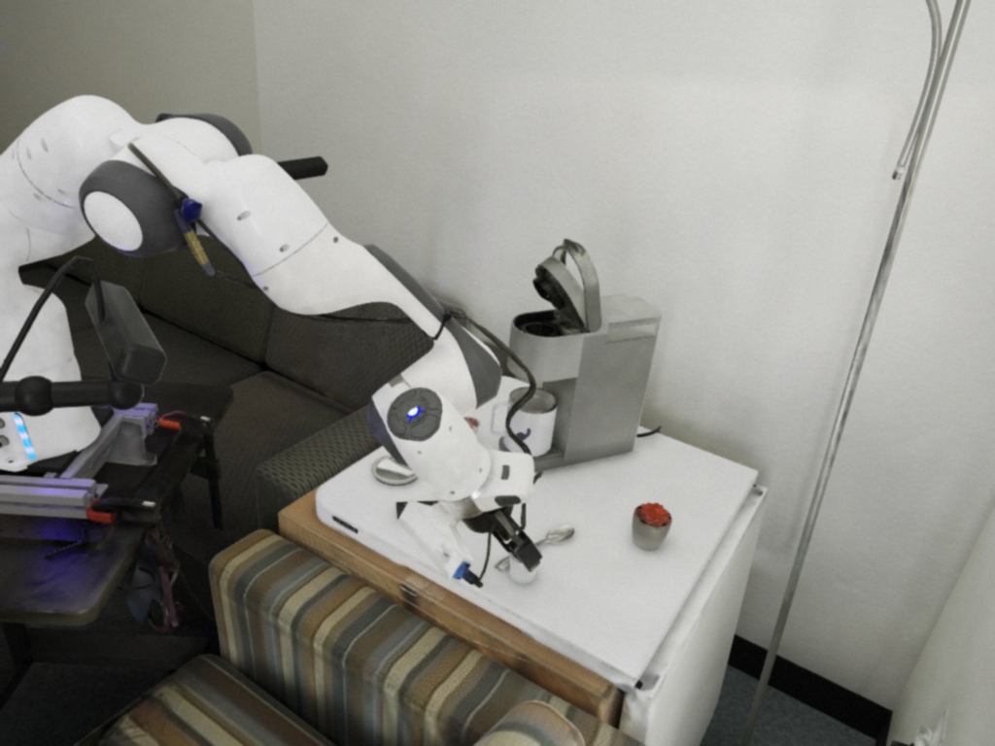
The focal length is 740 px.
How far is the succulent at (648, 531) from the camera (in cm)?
119.3
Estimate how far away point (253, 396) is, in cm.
195.7
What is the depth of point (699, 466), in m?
1.419
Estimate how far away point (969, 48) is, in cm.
117.9
